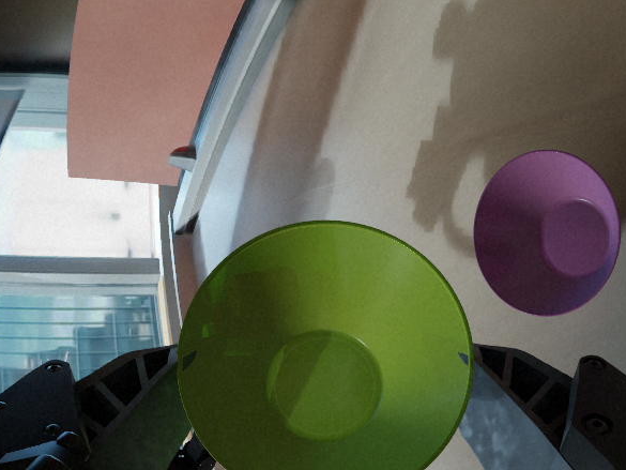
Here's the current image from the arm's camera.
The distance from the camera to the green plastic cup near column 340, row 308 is 5.5 inches.
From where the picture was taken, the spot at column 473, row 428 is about 2.7 inches away.
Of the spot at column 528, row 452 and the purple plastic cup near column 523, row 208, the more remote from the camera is the purple plastic cup near column 523, row 208.
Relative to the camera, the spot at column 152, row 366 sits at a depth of 3.2 inches.
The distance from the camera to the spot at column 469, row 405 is 2.9 inches.
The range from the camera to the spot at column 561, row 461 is 1.4 inches.
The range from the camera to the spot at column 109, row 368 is 2.7 inches.
